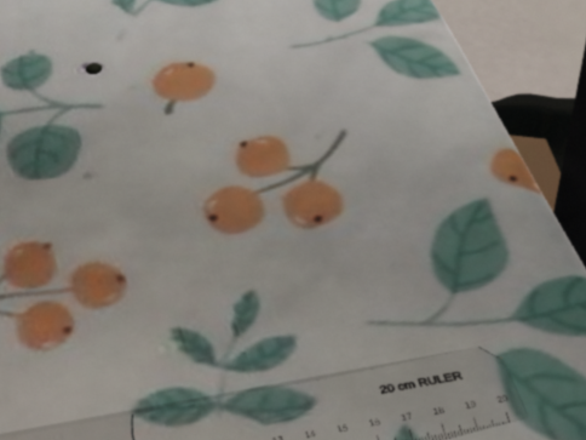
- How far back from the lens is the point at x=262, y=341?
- 44.7 cm.
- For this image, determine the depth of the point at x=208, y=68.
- 54.0 cm.
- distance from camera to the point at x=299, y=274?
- 46.7 cm.
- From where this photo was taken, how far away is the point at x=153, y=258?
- 47.3 cm.
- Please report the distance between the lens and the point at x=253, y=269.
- 46.8 cm.
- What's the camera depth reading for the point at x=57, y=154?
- 51.0 cm.
